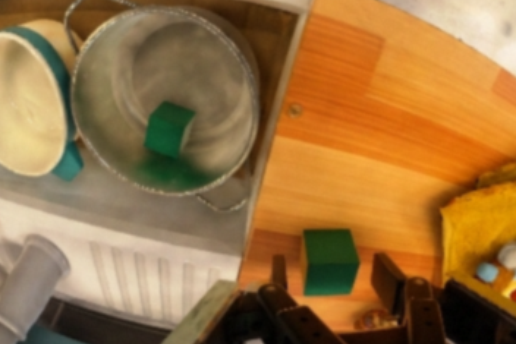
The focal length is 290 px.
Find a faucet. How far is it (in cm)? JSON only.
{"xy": [19, 297], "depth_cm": 13.0}
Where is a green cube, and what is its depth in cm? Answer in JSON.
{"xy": [326, 259], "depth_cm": 15.5}
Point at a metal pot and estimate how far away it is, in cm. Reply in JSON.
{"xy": [122, 91], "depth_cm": 19.8}
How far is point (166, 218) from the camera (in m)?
0.206
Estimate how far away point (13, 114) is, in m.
0.182
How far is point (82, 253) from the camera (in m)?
0.179
